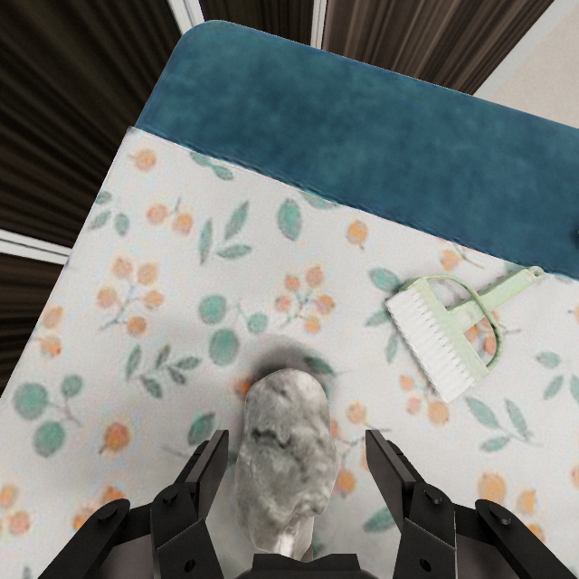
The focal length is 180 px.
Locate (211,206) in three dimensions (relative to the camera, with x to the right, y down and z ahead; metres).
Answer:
(-0.083, -0.087, 0.193)

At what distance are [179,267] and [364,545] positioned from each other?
0.305 metres

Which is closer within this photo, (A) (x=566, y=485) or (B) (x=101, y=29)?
(A) (x=566, y=485)

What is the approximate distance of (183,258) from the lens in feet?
0.614

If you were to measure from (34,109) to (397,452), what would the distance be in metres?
0.698

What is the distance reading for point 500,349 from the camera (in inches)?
6.52

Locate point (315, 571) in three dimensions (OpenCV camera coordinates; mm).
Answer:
(7, 79, 51)

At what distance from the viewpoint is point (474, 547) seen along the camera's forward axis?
2.40 inches

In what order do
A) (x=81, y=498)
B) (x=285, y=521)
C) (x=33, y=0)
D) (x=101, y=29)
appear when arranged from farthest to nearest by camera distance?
(x=101, y=29) → (x=33, y=0) → (x=81, y=498) → (x=285, y=521)

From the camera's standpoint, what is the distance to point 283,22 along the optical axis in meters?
0.534

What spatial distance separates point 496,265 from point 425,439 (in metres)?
0.185

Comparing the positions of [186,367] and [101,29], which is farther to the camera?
[101,29]

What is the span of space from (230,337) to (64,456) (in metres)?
0.182

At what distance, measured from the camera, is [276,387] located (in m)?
0.148

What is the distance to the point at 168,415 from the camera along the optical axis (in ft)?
0.562

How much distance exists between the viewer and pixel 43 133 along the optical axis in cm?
35.6

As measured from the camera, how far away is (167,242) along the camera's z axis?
0.189m
